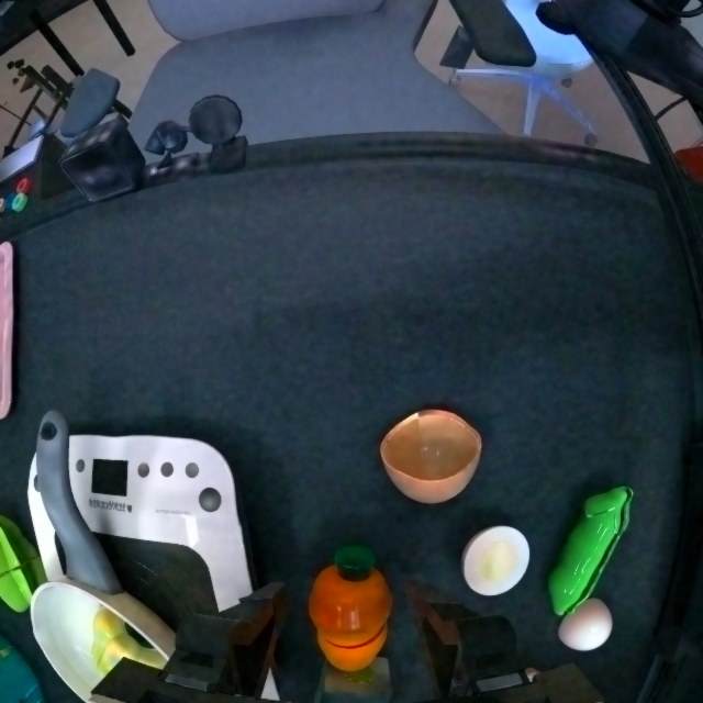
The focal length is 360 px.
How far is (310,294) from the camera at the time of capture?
0.193 m

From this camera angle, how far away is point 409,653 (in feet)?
0.542

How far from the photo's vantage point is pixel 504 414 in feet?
0.602

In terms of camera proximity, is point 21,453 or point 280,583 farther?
point 21,453

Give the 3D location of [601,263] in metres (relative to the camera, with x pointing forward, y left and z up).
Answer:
(0.194, -0.168, 0.059)

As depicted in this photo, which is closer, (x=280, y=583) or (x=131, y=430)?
(x=280, y=583)

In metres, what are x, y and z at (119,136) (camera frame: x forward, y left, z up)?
(0.163, 0.147, 0.136)

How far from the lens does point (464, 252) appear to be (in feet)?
0.641

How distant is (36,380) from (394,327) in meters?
0.255

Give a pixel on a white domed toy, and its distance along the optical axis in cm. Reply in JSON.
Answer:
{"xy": [484, 566], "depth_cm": 15.2}

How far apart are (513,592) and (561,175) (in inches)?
11.03

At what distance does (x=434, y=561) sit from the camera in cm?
17.4

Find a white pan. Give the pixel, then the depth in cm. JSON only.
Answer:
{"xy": [74, 592], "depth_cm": 13.1}

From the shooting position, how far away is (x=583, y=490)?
0.579 feet

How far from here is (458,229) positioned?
0.197 m

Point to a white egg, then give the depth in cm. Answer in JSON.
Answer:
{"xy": [577, 625], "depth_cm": 15.1}

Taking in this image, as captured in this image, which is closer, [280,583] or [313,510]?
[280,583]

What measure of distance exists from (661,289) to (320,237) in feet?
0.816

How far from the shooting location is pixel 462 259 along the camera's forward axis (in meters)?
0.195

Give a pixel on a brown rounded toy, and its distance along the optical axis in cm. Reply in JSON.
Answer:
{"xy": [434, 473], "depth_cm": 17.7}

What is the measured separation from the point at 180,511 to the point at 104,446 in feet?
0.199
